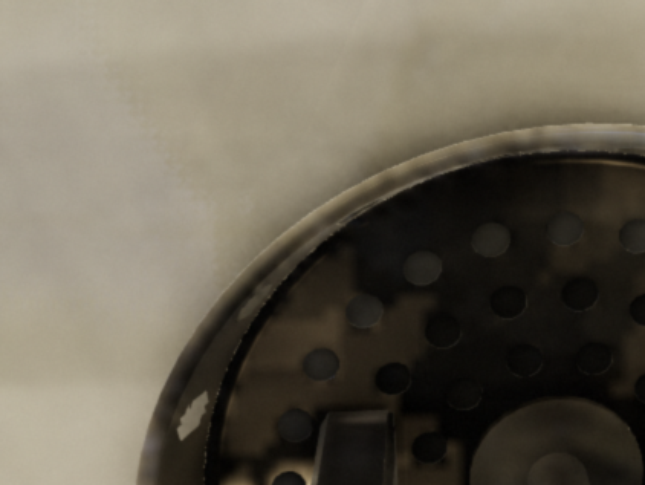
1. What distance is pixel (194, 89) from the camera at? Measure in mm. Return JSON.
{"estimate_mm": 173}
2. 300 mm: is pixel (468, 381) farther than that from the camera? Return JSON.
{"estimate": false}
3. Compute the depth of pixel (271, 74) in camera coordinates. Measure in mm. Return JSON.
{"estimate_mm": 172}
